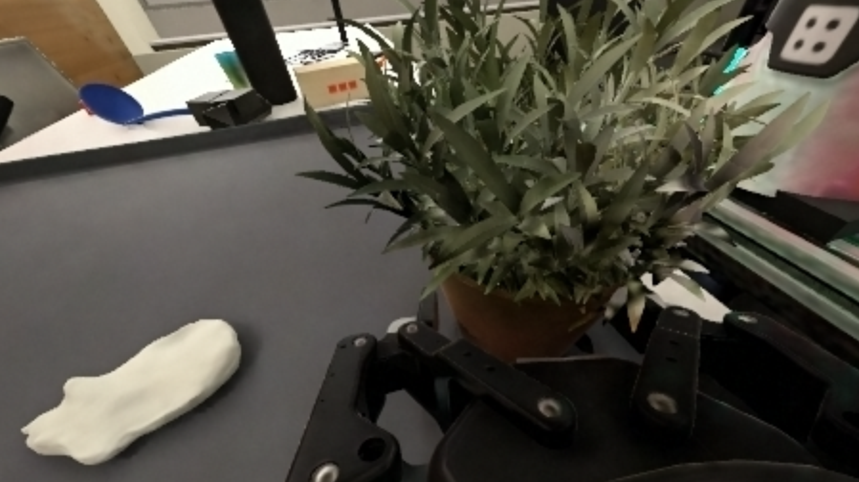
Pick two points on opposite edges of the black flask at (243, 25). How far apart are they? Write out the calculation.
Real size ≈ 7.2 cm
Endpoints: (228, 33), (267, 14)
Apparent size = √((267 - 228)² + (33 - 14)²) = 43 px
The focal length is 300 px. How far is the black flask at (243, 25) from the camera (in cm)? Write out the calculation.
Distance = focal length · real size / apparent size = 300 · 7.2 / 43 = 50.2 cm
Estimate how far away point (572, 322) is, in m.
0.106
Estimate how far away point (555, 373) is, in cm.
8.8
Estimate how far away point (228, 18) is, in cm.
48.8
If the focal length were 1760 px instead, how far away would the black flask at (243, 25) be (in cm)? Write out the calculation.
Distance = focal length · real size / apparent size = 1760 · 7.2 / 43 = 294.7 cm
